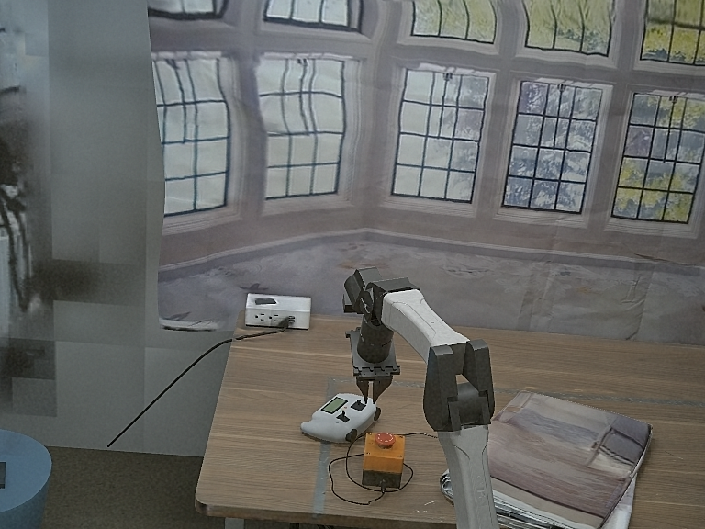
farther one between the white power outlet box located at [269, 317] and the orange button box located at [380, 455]	The white power outlet box.
physical length of the white power outlet box located at [269, 317]	0.14 meters.
the orange button box located at [380, 455] physical width	0.07 meters.
camera range to the white controller	2.56 meters.
Distance (the orange button box located at [380, 455], the white controller located at [354, 413])	0.18 meters.
